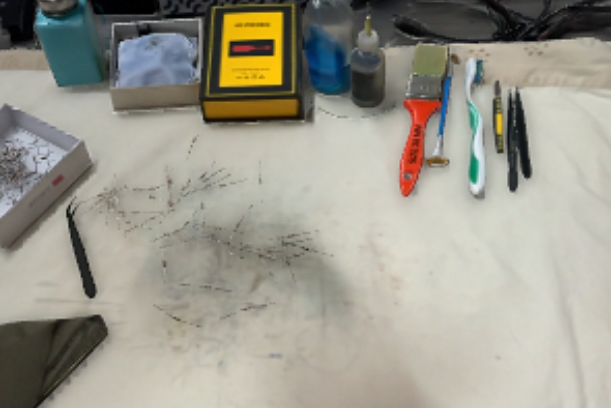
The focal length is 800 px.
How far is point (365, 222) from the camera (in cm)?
78.6
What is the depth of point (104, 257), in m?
0.776
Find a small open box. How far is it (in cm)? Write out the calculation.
Location: (193, 32)
Endpoints: (109, 65), (200, 65)
Apparent size = 200 - 109 = 91 px
True size ~ 10.1 cm
Depth = focal length * true size / apparent size = 800 * 10.1 / 91 = 88.8 cm
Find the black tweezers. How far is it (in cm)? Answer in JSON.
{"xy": [92, 288], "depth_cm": 75.3}
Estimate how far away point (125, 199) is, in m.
0.811
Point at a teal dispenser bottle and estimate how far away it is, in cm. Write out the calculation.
Location: (83, 61)
Endpoints: (43, 52), (97, 34)
Apparent size = sqrt((97 - 43)**2 + (52 - 34)**2) = 57 px
True size ~ 5.9 cm
Depth = focal length * true size / apparent size = 800 * 5.9 / 57 = 82.8 cm
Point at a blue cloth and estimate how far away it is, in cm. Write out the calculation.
Location: (158, 54)
Endpoints: (118, 60), (192, 60)
Apparent size = 192 - 118 = 74 px
True size ~ 8.2 cm
Depth = focal length * true size / apparent size = 800 * 8.2 / 74 = 88.6 cm
